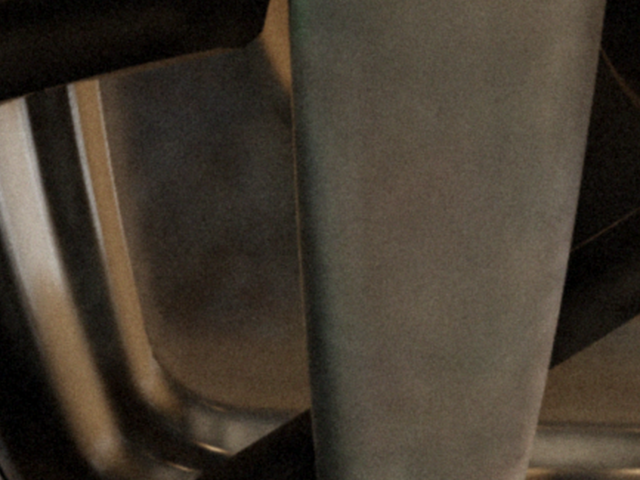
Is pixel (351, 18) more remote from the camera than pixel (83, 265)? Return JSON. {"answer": false}
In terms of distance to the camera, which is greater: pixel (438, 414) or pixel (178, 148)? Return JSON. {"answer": "pixel (178, 148)"}
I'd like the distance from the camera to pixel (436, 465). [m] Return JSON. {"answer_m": 0.047}
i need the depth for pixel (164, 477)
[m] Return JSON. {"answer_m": 0.155}
